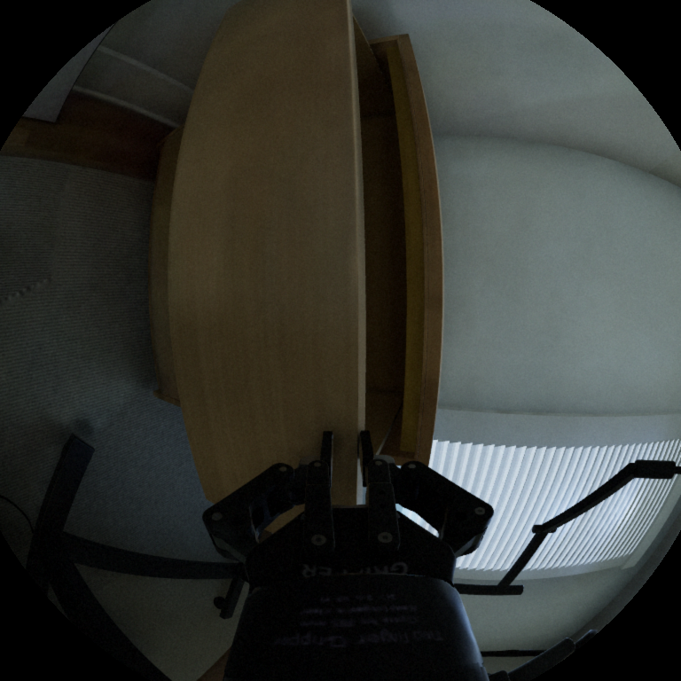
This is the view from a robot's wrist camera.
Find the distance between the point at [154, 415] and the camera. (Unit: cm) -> 70.4 cm
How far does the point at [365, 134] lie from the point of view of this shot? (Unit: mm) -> 539 mm
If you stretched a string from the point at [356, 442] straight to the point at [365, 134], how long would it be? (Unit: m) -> 0.696 m
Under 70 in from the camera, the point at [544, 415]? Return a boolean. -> True
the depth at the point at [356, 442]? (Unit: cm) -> 17.7 cm
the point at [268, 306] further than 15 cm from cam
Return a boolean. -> True
